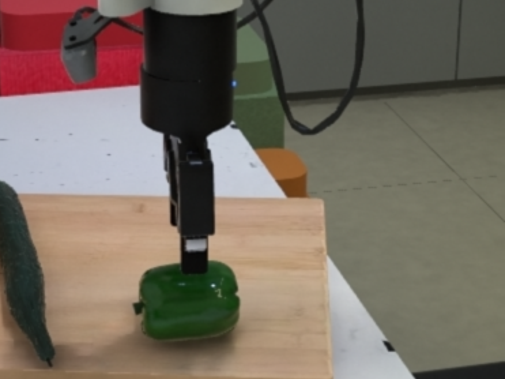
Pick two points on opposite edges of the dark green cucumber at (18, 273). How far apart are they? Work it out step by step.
Physical size ≈ 3.6 cm
Edge pixels: (4, 277), (42, 267)
Size in the image = √((42 − 4)² + (277 − 267)²) = 39 px
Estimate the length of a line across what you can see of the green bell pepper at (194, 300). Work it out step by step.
Physical size ≈ 9.2 cm
Edge pixels: (132, 305), (239, 297)
Size in the image = √((239 − 132)² + (305 − 297)²) = 107 px
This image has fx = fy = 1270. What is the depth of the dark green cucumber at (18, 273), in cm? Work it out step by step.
Distance from the camera = focal length × physical size / size in the image = 1270 × 3.6 / 39 = 117.2 cm
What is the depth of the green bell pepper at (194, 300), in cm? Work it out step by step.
Distance from the camera = focal length × physical size / size in the image = 1270 × 9.2 / 107 = 109.2 cm
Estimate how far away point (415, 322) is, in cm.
223.3
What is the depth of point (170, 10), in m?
0.947
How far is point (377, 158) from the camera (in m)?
2.946
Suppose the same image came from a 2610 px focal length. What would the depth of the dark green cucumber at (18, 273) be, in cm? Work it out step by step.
Distance from the camera = focal length × physical size / size in the image = 2610 × 3.6 / 39 = 240.9 cm
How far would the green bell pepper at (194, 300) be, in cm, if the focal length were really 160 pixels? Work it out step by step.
Distance from the camera = focal length × physical size / size in the image = 160 × 9.2 / 107 = 13.8 cm
